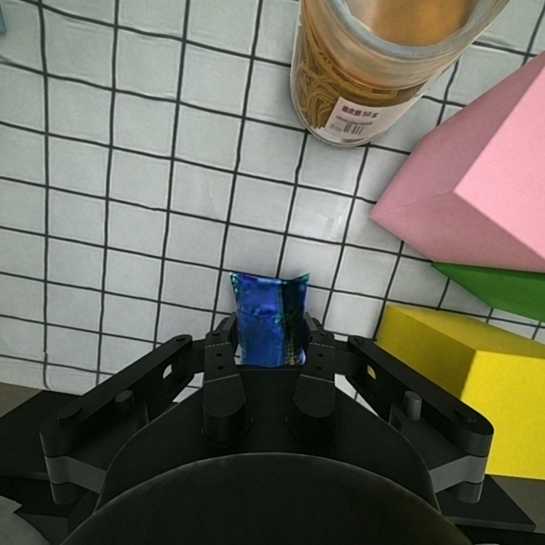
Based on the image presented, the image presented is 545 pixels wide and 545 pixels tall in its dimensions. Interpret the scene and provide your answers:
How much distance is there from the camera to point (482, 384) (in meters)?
0.091

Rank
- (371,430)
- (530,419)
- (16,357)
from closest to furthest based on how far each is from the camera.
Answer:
(371,430)
(530,419)
(16,357)

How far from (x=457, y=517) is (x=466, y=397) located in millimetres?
255

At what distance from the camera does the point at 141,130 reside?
0.135 meters

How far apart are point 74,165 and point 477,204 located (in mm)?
252

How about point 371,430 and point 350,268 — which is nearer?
point 371,430

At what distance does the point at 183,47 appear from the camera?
0.414ft

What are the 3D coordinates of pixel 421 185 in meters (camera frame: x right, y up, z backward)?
(0.083, 0.048, -0.101)

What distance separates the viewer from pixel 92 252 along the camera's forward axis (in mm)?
149

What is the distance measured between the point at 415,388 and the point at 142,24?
0.862 ft

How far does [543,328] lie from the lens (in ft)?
0.533

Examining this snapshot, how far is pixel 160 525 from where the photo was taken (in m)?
0.019

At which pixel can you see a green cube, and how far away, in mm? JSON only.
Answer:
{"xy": [518, 294], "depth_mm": 113}

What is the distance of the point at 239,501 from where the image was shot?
0.020 meters

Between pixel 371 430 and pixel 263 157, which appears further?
pixel 263 157

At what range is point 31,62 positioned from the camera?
0.127m

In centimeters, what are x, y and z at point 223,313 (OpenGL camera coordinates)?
(-4.3, -3.5, -15.8)

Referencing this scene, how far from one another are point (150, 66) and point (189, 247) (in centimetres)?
12.8

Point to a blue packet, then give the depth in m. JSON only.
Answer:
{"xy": [270, 327], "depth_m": 0.122}
